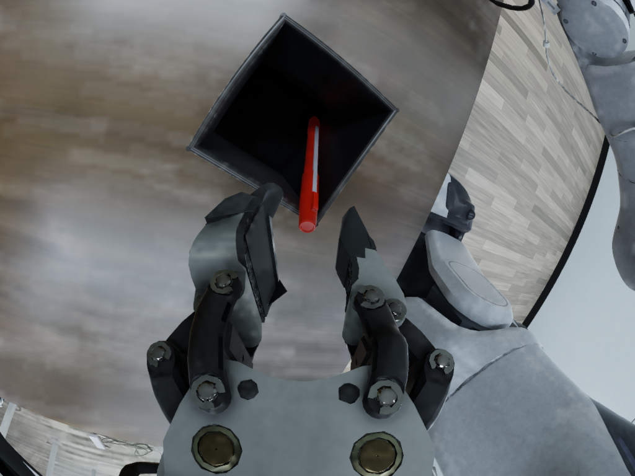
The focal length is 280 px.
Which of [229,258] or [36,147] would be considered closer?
[229,258]

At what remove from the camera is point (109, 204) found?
22.0cm

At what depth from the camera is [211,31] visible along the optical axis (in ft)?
0.605

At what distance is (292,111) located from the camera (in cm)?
23.6

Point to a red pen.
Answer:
(312, 176)

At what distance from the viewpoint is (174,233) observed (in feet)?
0.836

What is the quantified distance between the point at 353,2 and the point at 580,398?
1.588ft

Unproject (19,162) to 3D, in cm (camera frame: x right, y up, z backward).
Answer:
(-31.3, 8.0, -16.2)

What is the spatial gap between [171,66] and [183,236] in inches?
6.50

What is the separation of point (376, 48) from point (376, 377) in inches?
11.27

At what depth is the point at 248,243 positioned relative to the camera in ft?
0.295

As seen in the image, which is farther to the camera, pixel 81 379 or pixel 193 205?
pixel 81 379

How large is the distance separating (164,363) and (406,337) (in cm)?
8.0

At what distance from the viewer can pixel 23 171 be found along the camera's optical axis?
16.8 centimetres

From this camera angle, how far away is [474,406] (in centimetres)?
24.1

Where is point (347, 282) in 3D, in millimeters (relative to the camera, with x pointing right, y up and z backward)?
(13, -19, -115)

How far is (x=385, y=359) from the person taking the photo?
0.207ft

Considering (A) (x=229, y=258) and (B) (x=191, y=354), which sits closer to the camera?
(B) (x=191, y=354)
